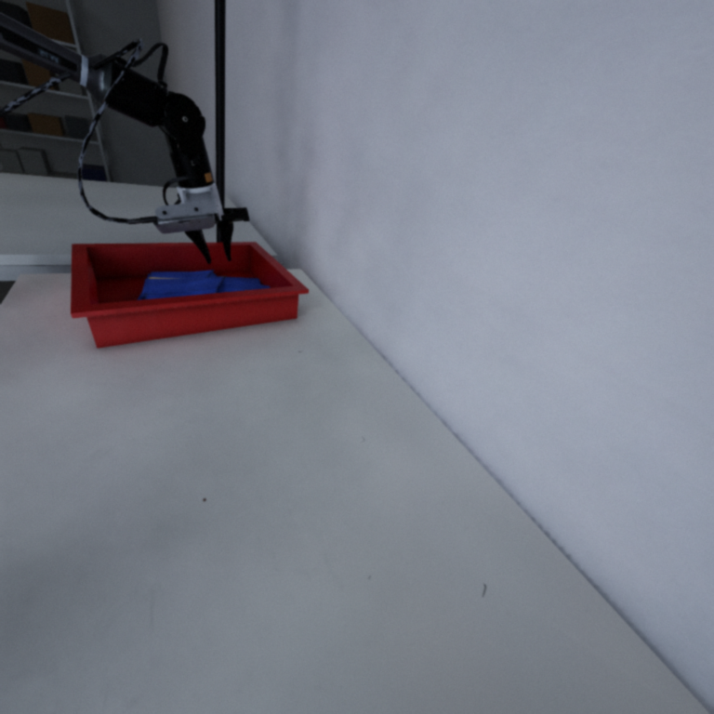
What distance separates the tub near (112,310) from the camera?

47.2 cm

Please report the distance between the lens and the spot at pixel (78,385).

43.6 cm

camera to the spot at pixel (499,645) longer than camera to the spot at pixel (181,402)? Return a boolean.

false

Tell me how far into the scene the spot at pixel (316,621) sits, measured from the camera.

27.0 cm

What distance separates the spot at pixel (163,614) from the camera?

25.8 cm

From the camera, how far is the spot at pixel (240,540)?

31.1 cm

